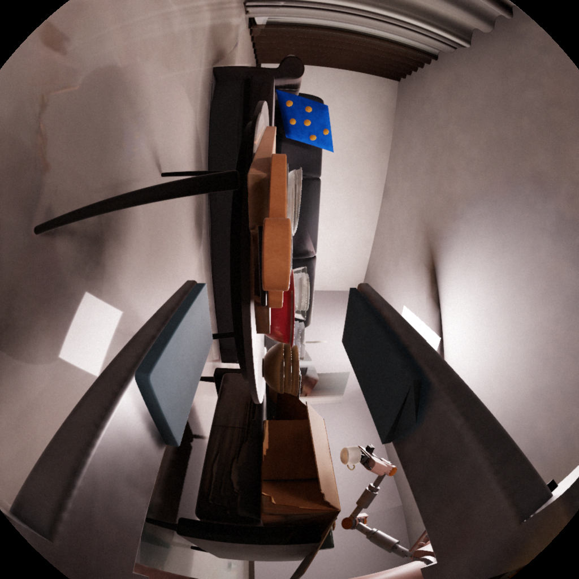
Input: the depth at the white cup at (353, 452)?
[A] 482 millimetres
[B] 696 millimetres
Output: [B]
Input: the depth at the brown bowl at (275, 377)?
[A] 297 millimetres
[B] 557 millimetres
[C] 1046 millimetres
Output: [B]
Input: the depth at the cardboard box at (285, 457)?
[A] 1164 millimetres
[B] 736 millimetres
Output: [B]
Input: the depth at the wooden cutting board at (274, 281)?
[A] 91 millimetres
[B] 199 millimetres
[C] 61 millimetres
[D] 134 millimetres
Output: [D]
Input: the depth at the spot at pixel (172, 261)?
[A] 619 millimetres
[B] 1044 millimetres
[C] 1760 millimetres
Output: [B]
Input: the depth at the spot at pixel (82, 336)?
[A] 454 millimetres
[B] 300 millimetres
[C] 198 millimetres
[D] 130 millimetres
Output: [A]
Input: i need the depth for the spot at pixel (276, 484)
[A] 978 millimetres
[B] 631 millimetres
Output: [B]
